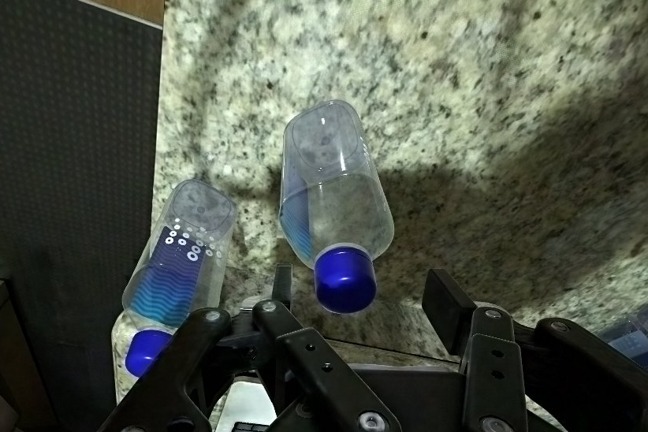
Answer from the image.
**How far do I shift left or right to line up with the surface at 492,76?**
That's 11.8 centimeters to the right.

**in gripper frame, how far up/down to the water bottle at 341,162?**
Go 4.7 centimeters up.

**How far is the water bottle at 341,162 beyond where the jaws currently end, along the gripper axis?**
5.4 centimeters forward.

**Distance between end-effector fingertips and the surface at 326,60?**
Approximately 18.2 centimeters.

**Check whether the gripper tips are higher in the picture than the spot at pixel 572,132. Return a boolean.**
False.

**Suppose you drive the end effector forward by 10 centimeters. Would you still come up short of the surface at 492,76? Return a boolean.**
True

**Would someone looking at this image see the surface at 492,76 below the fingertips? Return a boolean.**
False.

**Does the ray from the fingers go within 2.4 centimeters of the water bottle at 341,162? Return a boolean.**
False

